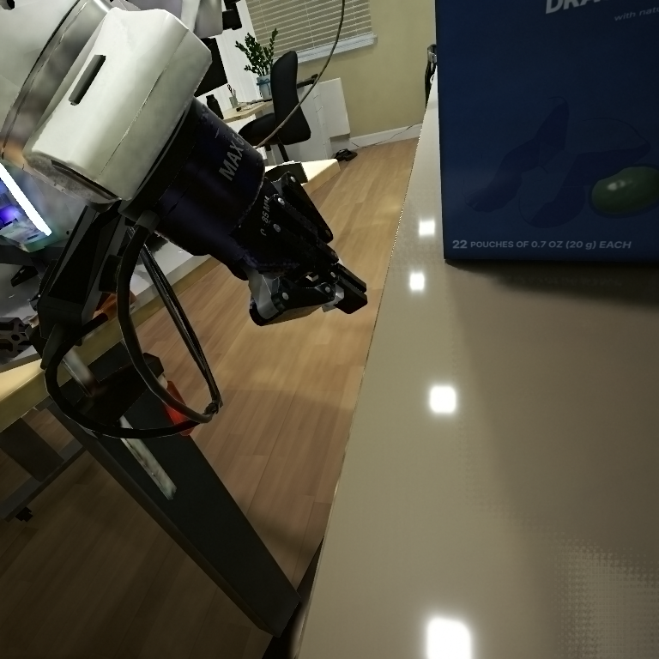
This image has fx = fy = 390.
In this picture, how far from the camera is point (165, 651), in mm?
Approx. 906 mm.

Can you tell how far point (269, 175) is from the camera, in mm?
Approx. 528 mm.

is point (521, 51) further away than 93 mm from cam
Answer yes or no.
Yes.

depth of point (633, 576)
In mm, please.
Approx. 86 mm.

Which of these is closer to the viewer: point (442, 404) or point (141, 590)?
Point (442, 404).

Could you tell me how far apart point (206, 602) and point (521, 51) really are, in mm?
Approx. 1196 mm.

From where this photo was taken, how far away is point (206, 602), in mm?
Approx. 970 mm.

